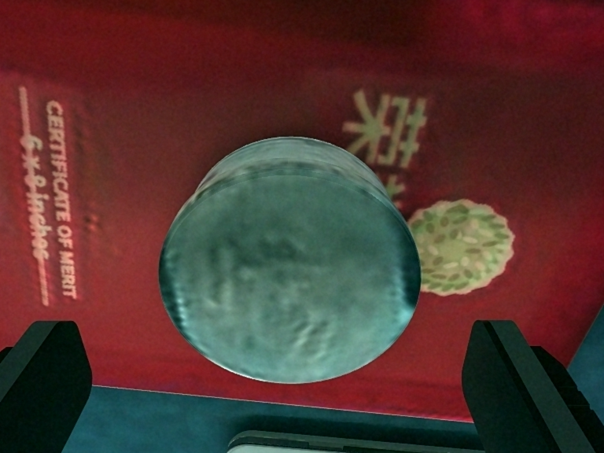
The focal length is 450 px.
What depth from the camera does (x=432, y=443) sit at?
0.21 m

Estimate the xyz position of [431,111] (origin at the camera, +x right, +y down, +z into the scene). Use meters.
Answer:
(0.035, -0.031, 0.123)

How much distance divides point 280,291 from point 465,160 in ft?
0.21

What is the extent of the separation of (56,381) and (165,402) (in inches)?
4.57

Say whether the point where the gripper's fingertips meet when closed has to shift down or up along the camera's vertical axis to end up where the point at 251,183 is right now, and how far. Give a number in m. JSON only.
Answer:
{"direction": "up", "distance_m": 0.034}

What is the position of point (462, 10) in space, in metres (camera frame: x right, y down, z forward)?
(0.040, -0.053, 0.111)

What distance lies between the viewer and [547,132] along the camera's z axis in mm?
126

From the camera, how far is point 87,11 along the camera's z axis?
112 millimetres

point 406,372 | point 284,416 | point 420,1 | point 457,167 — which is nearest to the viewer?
point 420,1

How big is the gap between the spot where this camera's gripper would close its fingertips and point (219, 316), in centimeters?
2.3

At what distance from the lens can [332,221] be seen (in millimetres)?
107

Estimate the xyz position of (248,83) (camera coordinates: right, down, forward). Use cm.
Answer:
(-1.4, -3.8, 12.0)

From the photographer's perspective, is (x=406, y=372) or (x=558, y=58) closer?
(x=558, y=58)

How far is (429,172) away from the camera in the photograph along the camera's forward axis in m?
0.13

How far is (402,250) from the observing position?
0.11 meters

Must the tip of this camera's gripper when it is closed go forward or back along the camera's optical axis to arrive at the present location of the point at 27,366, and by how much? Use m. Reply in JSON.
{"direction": "back", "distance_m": 0.024}

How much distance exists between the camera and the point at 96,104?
0.403 feet

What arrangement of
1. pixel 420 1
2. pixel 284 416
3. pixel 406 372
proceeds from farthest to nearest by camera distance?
1. pixel 284 416
2. pixel 406 372
3. pixel 420 1

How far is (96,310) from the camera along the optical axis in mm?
157

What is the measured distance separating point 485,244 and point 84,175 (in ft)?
0.41

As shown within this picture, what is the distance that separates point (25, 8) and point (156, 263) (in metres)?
0.08

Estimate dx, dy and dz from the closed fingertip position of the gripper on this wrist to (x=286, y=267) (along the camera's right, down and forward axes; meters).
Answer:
(0.002, -0.014, 0.008)

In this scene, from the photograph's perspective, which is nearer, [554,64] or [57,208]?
[554,64]

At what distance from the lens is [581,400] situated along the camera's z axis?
80 millimetres

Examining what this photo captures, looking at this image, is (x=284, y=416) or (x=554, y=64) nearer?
(x=554, y=64)

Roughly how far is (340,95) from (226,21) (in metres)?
0.04

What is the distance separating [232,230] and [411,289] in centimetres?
4.8
